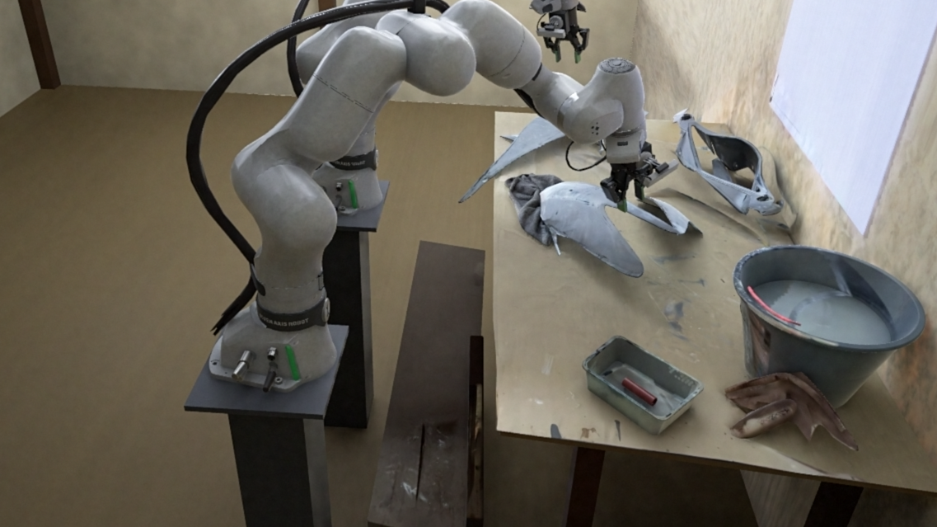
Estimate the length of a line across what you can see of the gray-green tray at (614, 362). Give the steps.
Real size: about 18.0 cm
Opposite edges: (595, 350), (682, 413)
Size in the image = sqrt((682 - 595)^2 + (413 - 350)^2) = 107 px
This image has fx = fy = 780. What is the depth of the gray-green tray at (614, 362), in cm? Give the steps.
Distance = focal length * real size / size in the image = 780 * 18.0 / 107 = 131.2 cm
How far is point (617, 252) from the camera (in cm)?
164.2
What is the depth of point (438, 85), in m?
1.190
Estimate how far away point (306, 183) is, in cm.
118.4
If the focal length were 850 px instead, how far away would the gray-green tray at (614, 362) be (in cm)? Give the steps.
Distance = focal length * real size / size in the image = 850 * 18.0 / 107 = 143.0 cm
